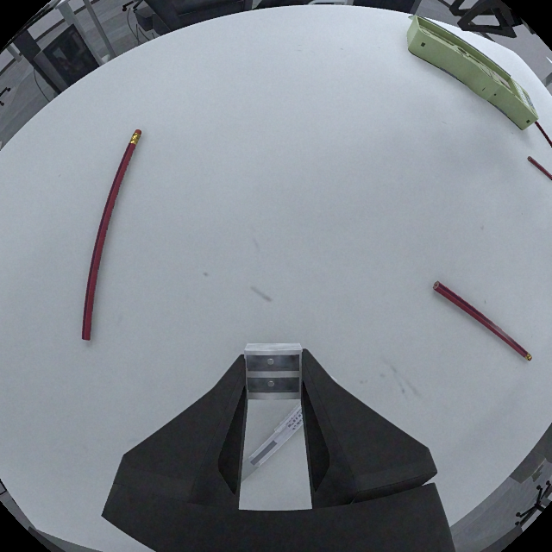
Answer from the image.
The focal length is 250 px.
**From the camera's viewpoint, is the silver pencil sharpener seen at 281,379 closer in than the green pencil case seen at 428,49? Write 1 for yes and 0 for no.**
1

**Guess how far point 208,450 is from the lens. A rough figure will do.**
2 inches

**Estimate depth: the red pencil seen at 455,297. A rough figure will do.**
7 inches

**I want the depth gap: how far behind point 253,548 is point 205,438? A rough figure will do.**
1 inch

